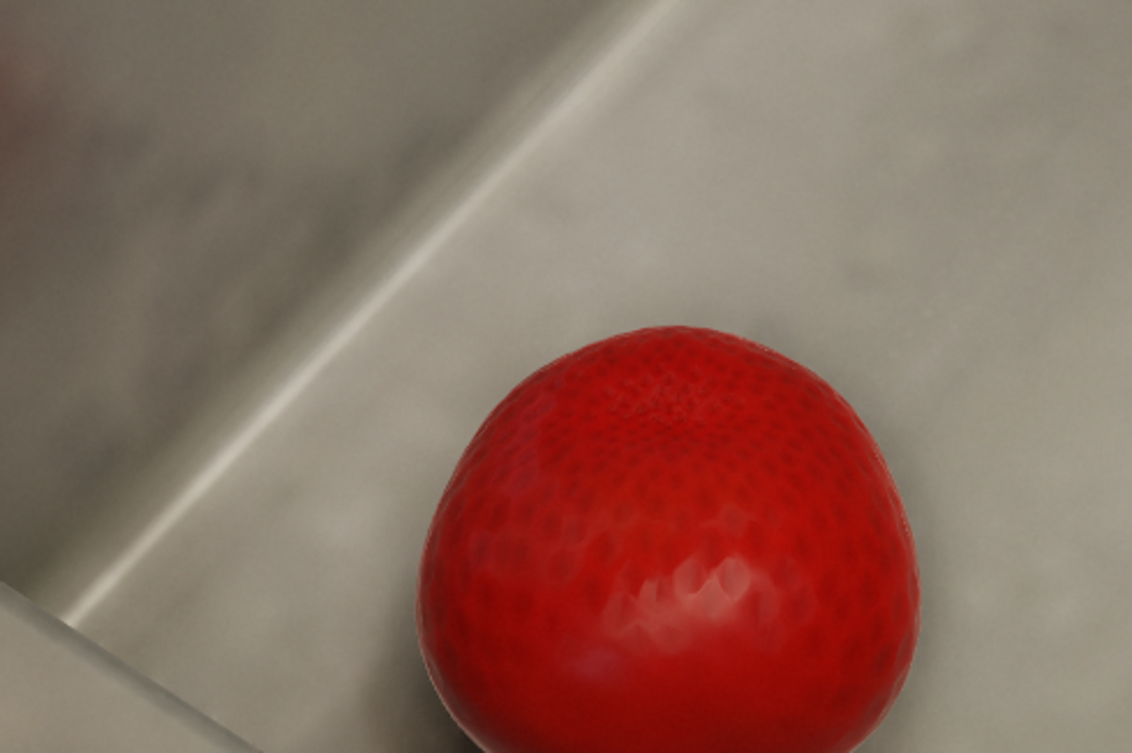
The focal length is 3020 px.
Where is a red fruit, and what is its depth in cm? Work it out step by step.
Location: (634, 594)
Edge pixels: (425, 539), (914, 539)
Size in the image = 914 - 425 = 489 px
True size ≈ 4.0 cm
Distance = focal length * true size / size in the image = 3020 * 4.0 / 489 = 24.7 cm
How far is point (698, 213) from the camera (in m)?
0.302
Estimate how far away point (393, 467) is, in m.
0.284
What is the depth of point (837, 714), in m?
0.243
